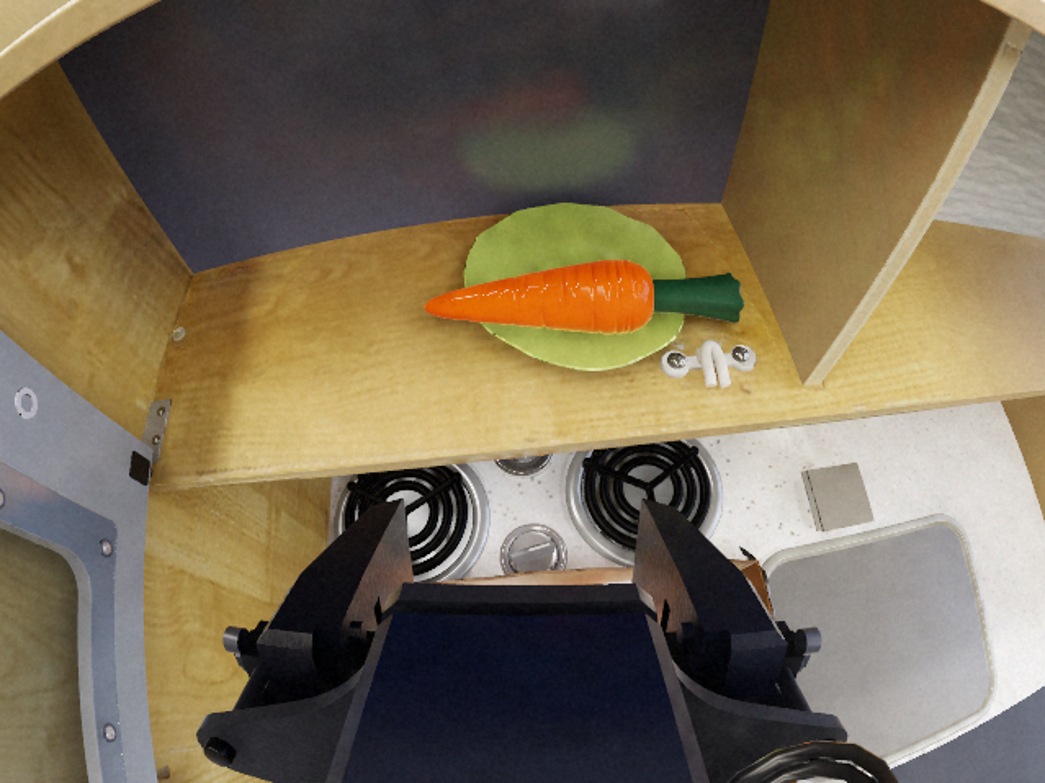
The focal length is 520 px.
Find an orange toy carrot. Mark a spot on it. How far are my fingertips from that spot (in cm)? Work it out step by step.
Where the fingertips would meet: pixel (522, 543), depth ≈ 12.5 cm
Orange toy carrot: pixel (617, 308), depth ≈ 18.5 cm
Ahead = object depth − fingertip depth = 18.5 − 12.5 = 6.0 cm
Right of the fingertips ≈ 3.4 cm
Down from the fingertips ≈ -7.3 cm
Distance = √(ahead² + right² + down²) = √(6.0² + 3.4² + (-7.3)²) = 10.0 cm
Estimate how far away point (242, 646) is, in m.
0.076
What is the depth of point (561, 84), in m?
0.186
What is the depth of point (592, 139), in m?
0.213
